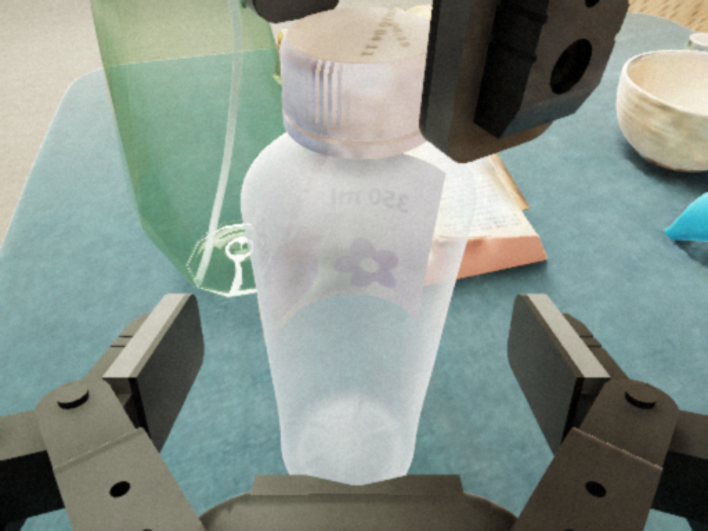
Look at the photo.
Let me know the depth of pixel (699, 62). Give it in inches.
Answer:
14.9 in
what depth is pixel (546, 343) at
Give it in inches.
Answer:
4.2 in
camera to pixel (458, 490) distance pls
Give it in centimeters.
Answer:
6.9 cm
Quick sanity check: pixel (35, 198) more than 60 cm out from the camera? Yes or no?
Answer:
no
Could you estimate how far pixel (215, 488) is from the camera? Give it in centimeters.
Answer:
19.7 cm
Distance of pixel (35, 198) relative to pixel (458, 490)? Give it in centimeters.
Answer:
37.7 cm
